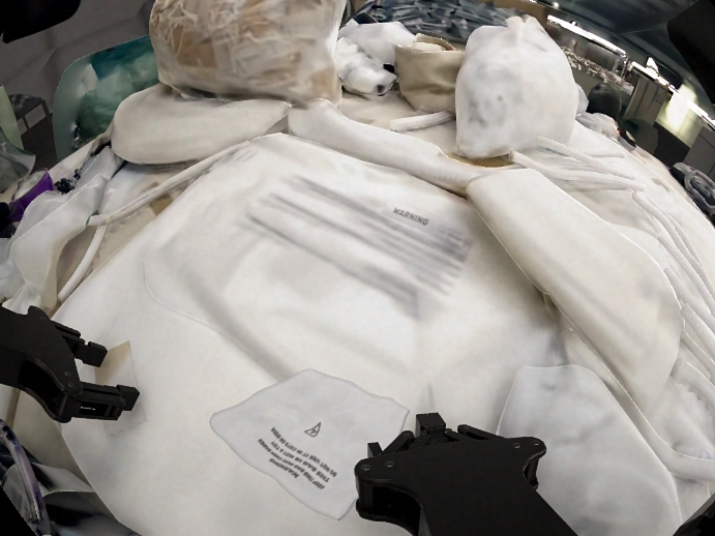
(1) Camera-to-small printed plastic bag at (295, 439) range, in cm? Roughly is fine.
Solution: 16
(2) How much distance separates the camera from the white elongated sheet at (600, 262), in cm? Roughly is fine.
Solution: 21
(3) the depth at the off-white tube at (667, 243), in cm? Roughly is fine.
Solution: 25
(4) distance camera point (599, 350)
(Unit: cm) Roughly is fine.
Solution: 17
